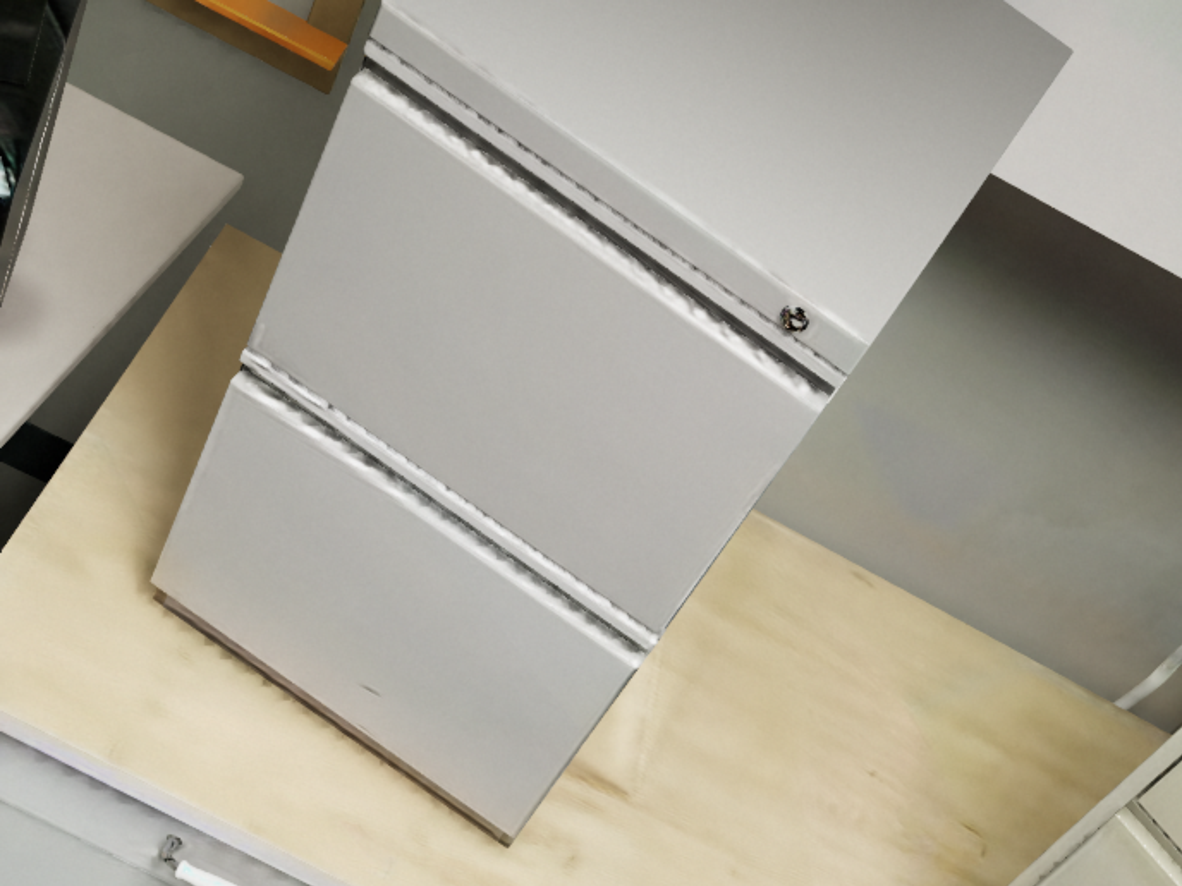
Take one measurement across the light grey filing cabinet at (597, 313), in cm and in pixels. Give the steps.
True size ~ 37.8 cm
Endpoints: (332, 127), (793, 451)
Apparent size = sqrt((793 - 332)**2 + (451 - 127)**2) = 563 px
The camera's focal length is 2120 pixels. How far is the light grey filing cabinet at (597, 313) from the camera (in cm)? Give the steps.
Depth = focal length * true size / apparent size = 2120 * 37.8 / 563 = 142.3 cm
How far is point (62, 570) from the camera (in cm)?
182.9
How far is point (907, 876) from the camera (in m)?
2.028
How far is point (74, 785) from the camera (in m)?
1.809
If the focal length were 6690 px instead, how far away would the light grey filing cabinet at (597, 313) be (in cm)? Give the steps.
Depth = focal length * true size / apparent size = 6690 * 37.8 / 563 = 449.2 cm
